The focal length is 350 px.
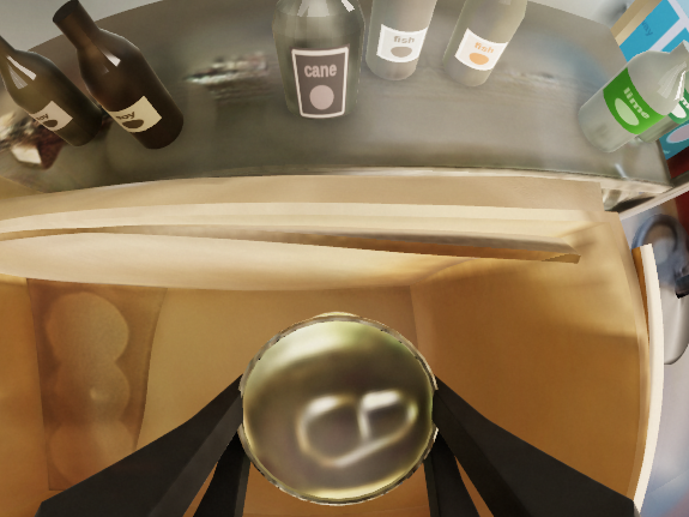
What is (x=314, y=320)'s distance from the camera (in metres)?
0.091

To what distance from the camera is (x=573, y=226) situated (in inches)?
2.88

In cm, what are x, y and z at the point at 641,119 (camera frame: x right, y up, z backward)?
(32.9, 15.0, -26.6)

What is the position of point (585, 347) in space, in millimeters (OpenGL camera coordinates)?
(72, -26, -85)

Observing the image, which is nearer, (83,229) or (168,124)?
(83,229)

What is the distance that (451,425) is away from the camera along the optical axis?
0.247 ft

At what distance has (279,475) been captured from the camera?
86 millimetres

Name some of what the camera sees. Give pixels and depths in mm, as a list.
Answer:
- lime drink bottle (654, 84): 225 mm
- can (349, 414): 90 mm
- dark bottle (108, 73): 203 mm
- small bottle (391, 54): 307 mm

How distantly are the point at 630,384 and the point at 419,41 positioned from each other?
331mm

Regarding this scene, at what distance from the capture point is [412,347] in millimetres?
91

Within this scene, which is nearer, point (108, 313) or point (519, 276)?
point (519, 276)

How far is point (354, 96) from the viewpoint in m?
0.313

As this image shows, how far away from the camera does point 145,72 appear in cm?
23.6

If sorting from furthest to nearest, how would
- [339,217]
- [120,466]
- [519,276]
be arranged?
[519,276]
[339,217]
[120,466]

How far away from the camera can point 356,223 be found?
0.259 feet

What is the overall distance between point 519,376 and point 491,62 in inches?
12.80

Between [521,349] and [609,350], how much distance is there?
0.157ft

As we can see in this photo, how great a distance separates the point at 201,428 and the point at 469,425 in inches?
2.32
